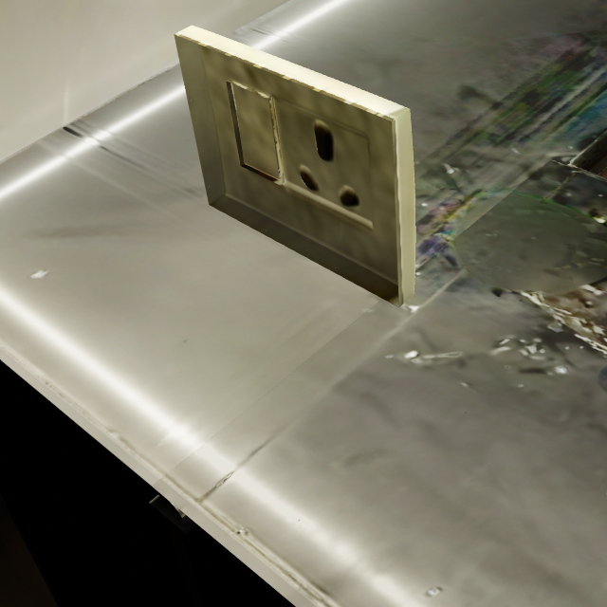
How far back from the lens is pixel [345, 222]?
Roughly 15.6 inches from the viewpoint.
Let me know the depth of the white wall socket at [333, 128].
Depth: 14.5 inches.
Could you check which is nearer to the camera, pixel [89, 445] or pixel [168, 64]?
Pixel [89, 445] is the nearer one.
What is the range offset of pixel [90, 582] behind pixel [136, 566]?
It's 9.9 inches deeper.
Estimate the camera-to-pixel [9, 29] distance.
I'd say 42.4 inches.
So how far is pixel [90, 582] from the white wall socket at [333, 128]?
About 40.8 inches.
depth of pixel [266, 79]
I'd estimate 14.9 inches.
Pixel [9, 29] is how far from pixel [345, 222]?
Just about 32.2 inches.
